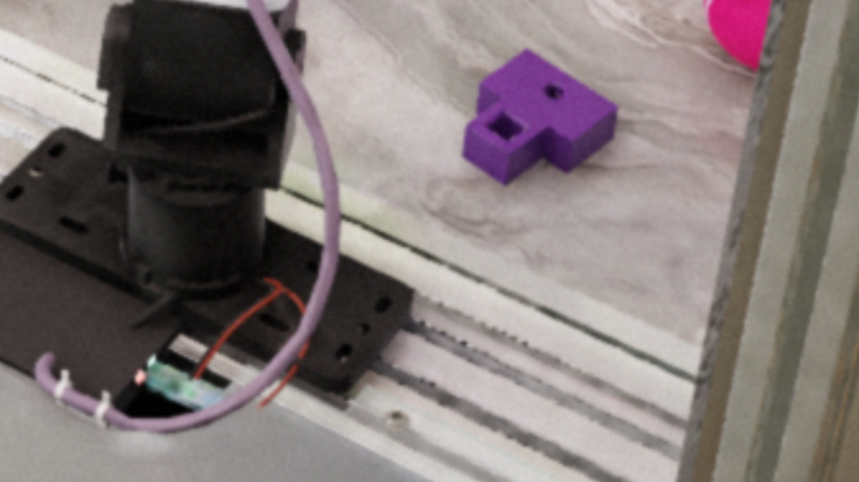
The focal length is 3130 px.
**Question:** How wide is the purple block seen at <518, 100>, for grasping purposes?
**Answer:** It's about 0.06 m across.

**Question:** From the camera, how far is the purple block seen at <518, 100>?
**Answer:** Maybe 1.52 m.

